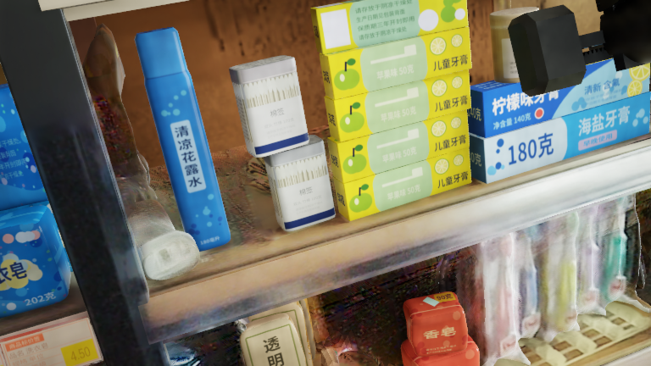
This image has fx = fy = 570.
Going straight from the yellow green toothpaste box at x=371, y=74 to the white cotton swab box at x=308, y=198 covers 136mm.
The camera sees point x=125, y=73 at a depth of 820mm.
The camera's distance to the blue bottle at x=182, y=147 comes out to 527mm.
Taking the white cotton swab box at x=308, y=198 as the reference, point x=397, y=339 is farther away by 190mm.
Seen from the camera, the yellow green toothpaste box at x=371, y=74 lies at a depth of 537mm.
